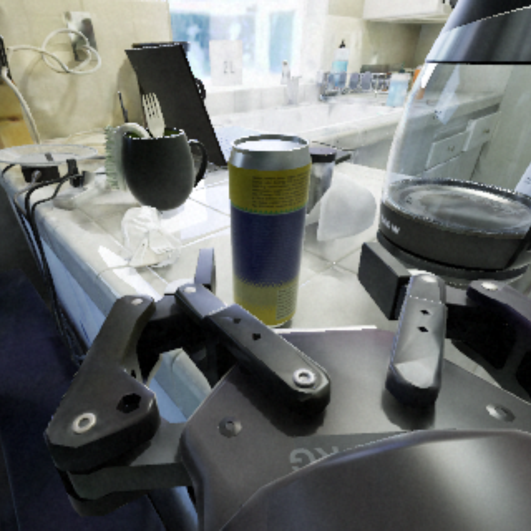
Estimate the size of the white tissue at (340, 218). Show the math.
Real size ~ 6.8 cm
Edge pixels: (325, 240), (364, 185)
Apparent size = sqrt((364 - 325)**2 + (240 - 185)**2) = 67 px
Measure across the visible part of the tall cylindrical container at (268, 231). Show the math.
Real size ~ 5.3 cm
Edge pixels: (231, 231), (304, 231)
Apparent size = 304 - 231 = 73 px
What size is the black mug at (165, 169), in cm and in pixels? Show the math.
Real size ~ 13.0 cm
Edge pixels: (165, 128), (165, 210)
Apparent size = 210 - 128 = 82 px
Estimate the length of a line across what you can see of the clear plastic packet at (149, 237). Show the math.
Real size ~ 6.7 cm
Edge pixels: (124, 237), (178, 239)
Apparent size = sqrt((178 - 124)**2 + (239 - 237)**2) = 54 px
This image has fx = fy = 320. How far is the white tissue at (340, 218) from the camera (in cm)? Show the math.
Distance from the camera = focal length * real size / apparent size = 320 * 6.8 / 67 = 32.5 cm
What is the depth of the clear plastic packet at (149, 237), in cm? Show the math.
Distance from the camera = focal length * real size / apparent size = 320 * 6.7 / 54 = 39.7 cm
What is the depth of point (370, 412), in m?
0.07
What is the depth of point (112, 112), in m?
1.08
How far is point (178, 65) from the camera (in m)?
0.56
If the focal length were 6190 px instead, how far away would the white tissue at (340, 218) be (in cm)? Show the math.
Distance from the camera = focal length * real size / apparent size = 6190 * 6.8 / 67 = 628.2 cm
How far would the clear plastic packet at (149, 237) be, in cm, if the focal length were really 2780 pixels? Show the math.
Distance from the camera = focal length * real size / apparent size = 2780 * 6.7 / 54 = 344.9 cm
